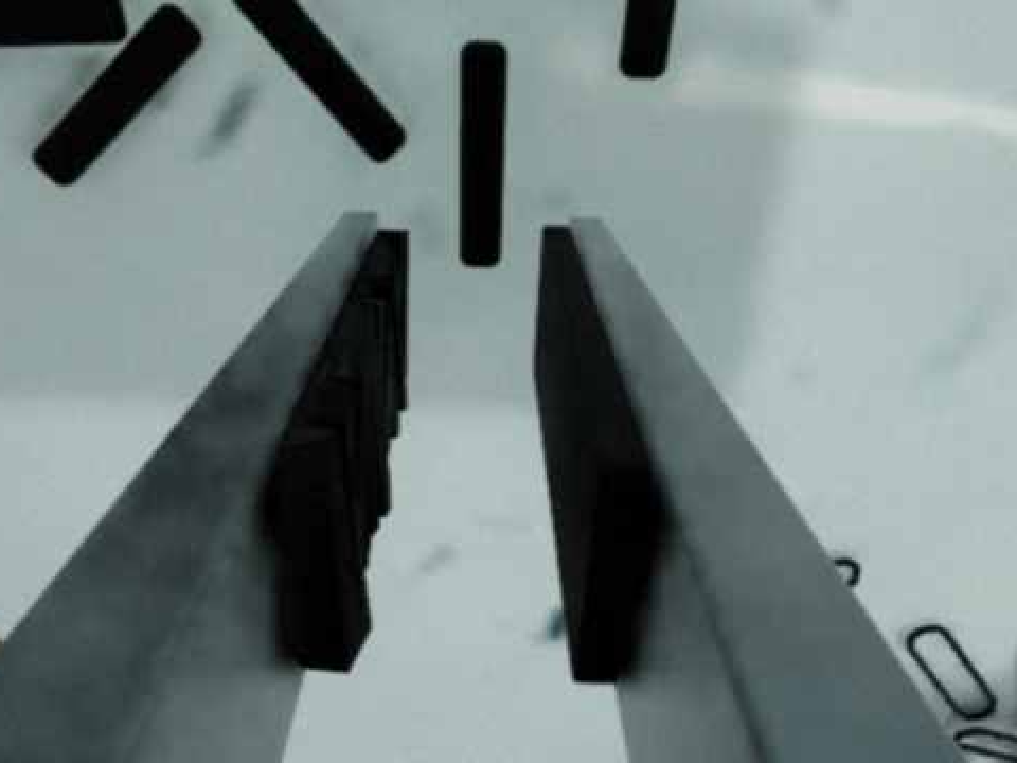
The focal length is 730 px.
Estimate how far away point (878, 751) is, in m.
0.03
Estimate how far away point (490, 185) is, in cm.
8.6
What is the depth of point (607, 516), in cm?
4.3
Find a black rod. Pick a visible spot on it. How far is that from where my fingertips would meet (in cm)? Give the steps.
Where the fingertips would meet: pixel (471, 298), depth ≈ 8.7 cm
Black rod: pixel (484, 210), depth ≈ 8.8 cm
Forward = object depth - fingertip depth = 8.8 - 8.7 = 0.1 cm
Right of the fingertips ≈ 0.2 cm
Down from the fingertips ≈ -1.1 cm
Total distance = √(forward² + right² + down²) = √(0.1² + 0.2² + (-1.1)²) = 1.1 cm
